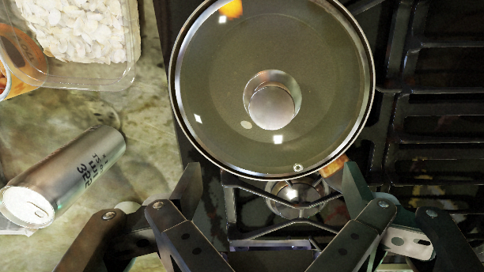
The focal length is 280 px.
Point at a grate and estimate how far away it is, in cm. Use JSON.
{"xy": [375, 133], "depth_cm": 37.2}
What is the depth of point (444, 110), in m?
0.358
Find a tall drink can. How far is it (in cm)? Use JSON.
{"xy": [46, 190], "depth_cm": 27.2}
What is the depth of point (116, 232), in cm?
11.3
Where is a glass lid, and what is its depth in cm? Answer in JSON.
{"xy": [255, 77], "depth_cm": 25.6}
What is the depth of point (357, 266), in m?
0.093
